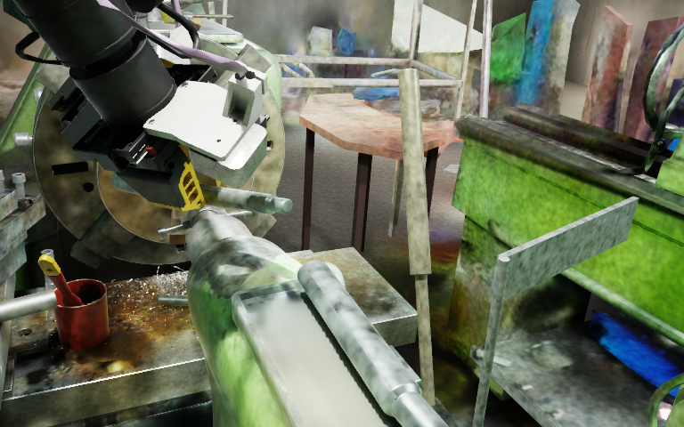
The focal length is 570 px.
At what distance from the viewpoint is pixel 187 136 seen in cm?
37.0

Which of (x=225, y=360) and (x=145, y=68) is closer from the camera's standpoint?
(x=145, y=68)

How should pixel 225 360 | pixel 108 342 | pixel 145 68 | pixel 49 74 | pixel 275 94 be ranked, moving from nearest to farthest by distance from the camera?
pixel 145 68, pixel 225 360, pixel 108 342, pixel 49 74, pixel 275 94

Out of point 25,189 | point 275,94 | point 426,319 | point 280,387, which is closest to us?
point 280,387

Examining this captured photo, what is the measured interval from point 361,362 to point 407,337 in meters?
0.458

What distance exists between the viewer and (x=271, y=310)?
1.373ft

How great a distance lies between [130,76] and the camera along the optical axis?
0.372 metres

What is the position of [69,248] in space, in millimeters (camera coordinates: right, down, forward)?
(-528, 68, 1099)

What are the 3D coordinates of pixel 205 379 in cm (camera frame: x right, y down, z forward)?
(-16.2, 19.6, 67.0)

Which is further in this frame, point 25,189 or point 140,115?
point 25,189

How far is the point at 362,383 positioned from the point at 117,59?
10.35 inches

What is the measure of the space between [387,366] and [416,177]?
21.8 centimetres

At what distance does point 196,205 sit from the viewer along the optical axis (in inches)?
18.10

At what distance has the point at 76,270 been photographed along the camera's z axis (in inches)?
44.11

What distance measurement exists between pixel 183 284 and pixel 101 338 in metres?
0.151

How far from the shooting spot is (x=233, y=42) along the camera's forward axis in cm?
111.1

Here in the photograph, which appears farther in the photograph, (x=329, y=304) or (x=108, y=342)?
(x=108, y=342)

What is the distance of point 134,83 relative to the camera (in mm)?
376

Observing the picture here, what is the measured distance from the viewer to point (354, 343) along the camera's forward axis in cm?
35.3

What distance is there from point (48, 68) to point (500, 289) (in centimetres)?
66.8

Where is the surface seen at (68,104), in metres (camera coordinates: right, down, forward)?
(-0.257, -0.103, 0.532)

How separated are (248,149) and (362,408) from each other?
180mm

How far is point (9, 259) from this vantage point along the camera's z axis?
66.7 cm
